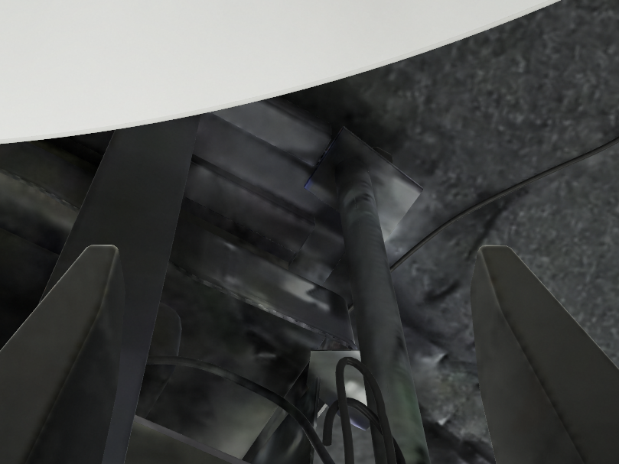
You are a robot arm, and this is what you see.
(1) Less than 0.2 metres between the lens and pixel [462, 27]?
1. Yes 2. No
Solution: 2
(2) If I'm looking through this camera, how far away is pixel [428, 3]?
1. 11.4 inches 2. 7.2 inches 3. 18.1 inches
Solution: 1
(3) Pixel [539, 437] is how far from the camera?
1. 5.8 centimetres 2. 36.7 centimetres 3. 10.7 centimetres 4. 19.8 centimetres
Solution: 3
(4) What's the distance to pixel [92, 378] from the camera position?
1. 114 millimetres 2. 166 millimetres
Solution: 1
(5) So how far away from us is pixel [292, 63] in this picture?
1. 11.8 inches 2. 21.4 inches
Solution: 1
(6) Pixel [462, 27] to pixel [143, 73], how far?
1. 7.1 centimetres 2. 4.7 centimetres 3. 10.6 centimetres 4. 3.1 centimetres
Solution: 3
